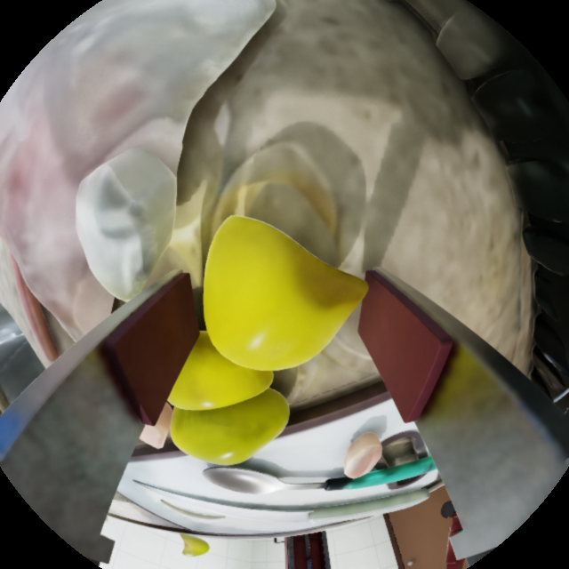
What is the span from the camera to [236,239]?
0.167 feet

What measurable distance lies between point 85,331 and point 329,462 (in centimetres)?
15.6

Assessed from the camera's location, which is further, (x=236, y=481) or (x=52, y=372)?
(x=236, y=481)

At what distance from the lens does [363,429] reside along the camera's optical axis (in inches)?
4.26

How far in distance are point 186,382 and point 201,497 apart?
17.2 centimetres

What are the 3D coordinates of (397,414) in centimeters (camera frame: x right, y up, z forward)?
(6.4, -7.3, 10.6)

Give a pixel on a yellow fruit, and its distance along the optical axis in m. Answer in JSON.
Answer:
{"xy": [248, 262], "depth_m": 0.049}

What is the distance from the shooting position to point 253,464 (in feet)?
0.381

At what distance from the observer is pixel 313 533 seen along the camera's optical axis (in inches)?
18.63

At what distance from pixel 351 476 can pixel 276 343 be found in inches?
4.76

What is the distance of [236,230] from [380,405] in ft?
0.360

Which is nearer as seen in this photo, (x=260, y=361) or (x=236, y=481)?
(x=260, y=361)

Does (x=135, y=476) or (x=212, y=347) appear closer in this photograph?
(x=212, y=347)

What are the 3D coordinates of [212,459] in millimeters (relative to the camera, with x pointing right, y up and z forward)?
(-31, -75, 77)

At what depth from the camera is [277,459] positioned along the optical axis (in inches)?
4.50

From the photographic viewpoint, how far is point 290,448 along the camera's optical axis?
111mm

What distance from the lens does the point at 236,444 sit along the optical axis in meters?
0.075

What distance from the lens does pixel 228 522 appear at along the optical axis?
164 millimetres

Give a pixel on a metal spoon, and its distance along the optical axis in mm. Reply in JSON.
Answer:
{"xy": [266, 481], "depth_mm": 117}
